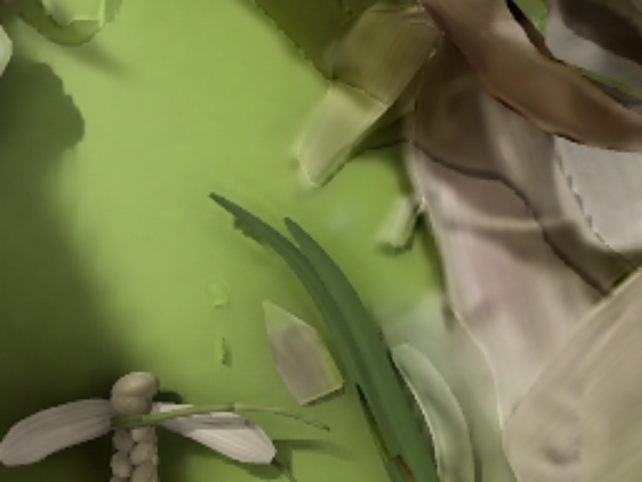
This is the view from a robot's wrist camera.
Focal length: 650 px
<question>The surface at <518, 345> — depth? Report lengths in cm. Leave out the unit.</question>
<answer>15.1</answer>
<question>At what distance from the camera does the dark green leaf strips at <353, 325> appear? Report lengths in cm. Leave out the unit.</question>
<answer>14.5</answer>
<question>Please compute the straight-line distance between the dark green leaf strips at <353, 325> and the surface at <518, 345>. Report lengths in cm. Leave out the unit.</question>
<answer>3.8</answer>
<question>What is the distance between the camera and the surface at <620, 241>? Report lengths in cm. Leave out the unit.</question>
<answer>15.8</answer>
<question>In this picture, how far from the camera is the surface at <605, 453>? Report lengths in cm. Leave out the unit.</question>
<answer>13.6</answer>
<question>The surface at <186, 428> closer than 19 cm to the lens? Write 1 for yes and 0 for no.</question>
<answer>1</answer>
